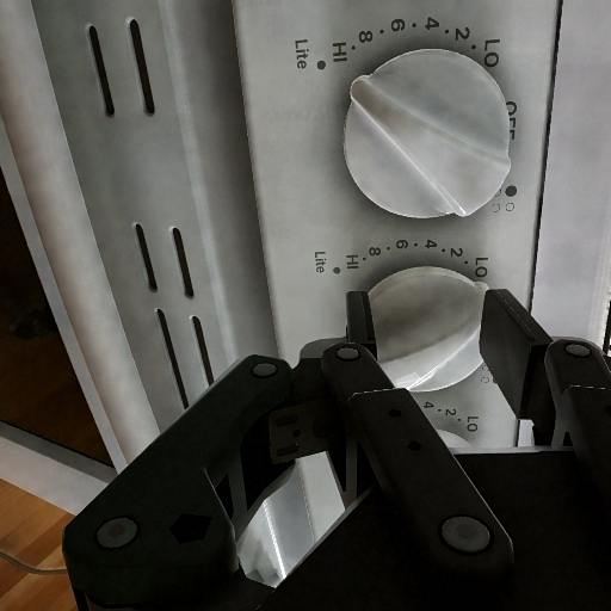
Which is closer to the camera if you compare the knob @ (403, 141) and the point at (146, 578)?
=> The point at (146, 578).
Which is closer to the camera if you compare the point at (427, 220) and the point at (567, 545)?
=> The point at (567, 545).
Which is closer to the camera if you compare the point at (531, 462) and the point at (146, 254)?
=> The point at (531, 462).
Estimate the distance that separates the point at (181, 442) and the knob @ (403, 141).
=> 10.4 cm.
